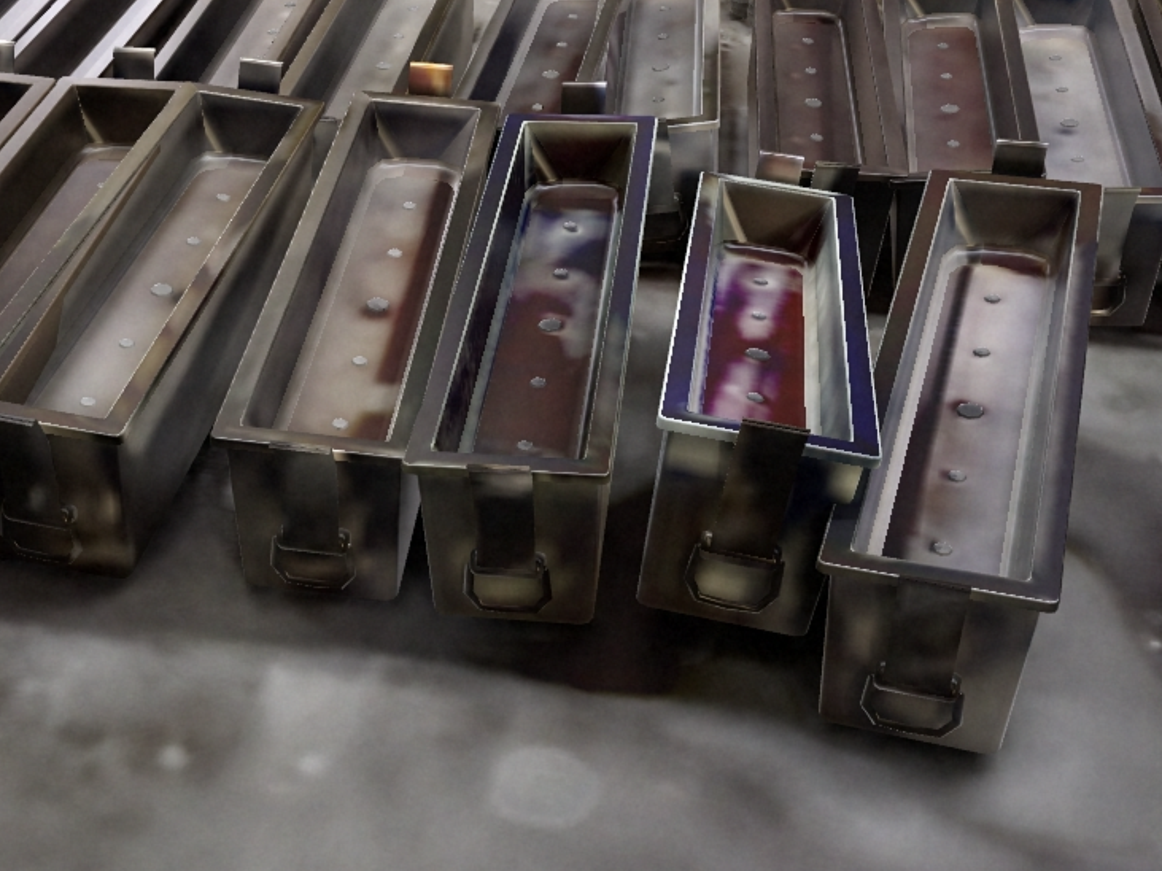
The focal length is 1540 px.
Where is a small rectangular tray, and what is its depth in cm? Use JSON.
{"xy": [744, 355], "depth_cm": 28.0}
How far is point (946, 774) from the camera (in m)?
0.233
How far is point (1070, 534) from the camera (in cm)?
28.5
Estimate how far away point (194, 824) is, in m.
0.222
